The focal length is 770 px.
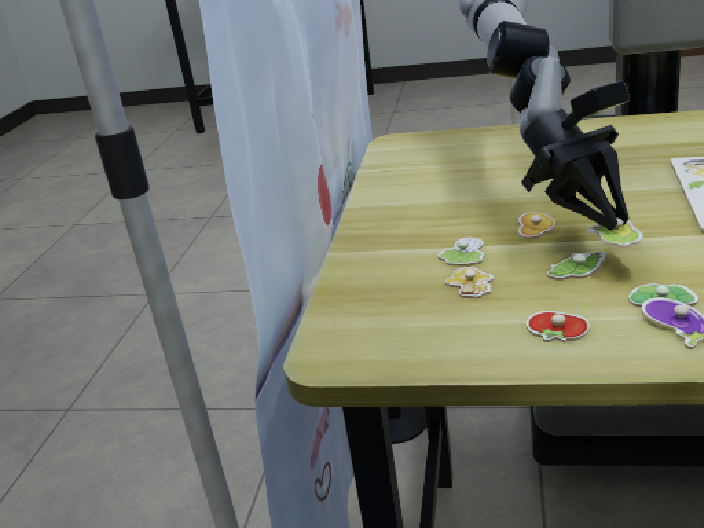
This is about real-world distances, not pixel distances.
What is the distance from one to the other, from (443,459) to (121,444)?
0.81 m

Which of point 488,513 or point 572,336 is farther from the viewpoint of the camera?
point 488,513

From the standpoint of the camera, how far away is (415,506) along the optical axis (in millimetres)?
1574

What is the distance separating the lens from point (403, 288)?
0.87m

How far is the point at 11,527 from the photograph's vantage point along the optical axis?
5.501 ft

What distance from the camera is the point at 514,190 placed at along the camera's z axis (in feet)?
3.49

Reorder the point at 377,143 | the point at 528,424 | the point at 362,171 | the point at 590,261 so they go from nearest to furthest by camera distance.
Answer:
the point at 590,261, the point at 362,171, the point at 377,143, the point at 528,424

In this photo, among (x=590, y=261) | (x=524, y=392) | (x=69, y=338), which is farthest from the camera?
(x=69, y=338)

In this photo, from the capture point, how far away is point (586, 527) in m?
1.47

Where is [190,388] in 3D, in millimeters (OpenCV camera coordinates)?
(-139, 107, 666)

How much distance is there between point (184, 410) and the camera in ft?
2.22

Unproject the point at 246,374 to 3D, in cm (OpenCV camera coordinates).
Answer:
(-28.2, 29.7, 207.1)

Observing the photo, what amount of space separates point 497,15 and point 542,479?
99.0 centimetres

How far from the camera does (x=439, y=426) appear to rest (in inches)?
59.08

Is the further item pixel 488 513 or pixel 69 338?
pixel 69 338

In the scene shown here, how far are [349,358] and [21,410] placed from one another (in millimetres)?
1602

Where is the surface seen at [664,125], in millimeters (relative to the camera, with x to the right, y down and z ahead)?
(489, -216, 1208)

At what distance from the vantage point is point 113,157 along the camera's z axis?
1.849ft

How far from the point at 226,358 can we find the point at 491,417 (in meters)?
0.77

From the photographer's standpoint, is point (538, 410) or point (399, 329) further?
point (538, 410)

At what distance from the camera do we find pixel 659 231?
35.60 inches

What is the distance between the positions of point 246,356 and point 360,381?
1.46m

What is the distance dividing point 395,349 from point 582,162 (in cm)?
28.2
